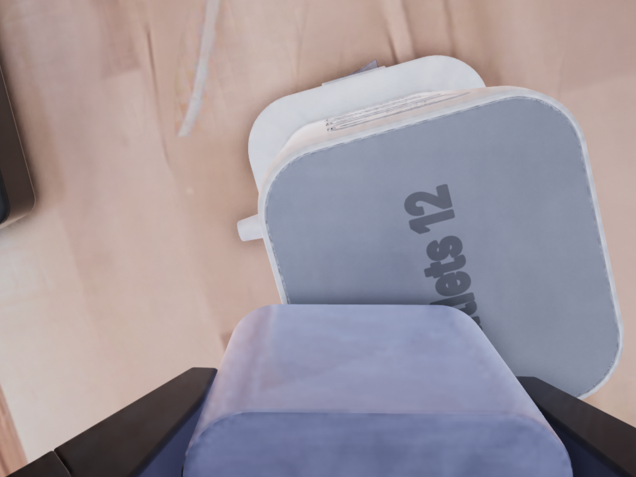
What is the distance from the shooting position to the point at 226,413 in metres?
0.08

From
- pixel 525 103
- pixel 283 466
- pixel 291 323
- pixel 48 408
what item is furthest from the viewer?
pixel 48 408

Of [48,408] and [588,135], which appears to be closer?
[588,135]

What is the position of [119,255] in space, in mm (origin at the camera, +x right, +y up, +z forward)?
(-78, -7, 286)

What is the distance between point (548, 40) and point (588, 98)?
0.03m

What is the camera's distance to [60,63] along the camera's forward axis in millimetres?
273

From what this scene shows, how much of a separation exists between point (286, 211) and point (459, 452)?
2.56 inches

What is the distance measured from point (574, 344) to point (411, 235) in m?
0.04

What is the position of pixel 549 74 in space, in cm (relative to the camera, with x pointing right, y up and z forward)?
(8.5, 6.0, 27.3)

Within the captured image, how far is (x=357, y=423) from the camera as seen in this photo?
76 millimetres

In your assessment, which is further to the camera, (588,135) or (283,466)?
(588,135)

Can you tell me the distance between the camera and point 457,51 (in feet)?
0.89

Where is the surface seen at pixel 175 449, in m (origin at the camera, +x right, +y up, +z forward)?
(-0.016, -0.024, 0.082)

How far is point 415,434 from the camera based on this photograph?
0.251ft

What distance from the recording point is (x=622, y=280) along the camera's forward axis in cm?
28.7

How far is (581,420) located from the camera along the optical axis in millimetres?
88

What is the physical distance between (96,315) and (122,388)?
0.03 m

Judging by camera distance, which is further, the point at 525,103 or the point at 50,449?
the point at 50,449

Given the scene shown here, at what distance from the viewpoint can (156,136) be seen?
0.28m

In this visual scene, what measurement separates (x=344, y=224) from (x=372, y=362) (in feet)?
0.15

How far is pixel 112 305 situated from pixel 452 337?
0.21 metres

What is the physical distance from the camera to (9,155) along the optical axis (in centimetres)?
26.2

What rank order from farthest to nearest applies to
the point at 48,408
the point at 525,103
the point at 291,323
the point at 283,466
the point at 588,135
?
the point at 48,408 > the point at 588,135 > the point at 525,103 > the point at 291,323 > the point at 283,466
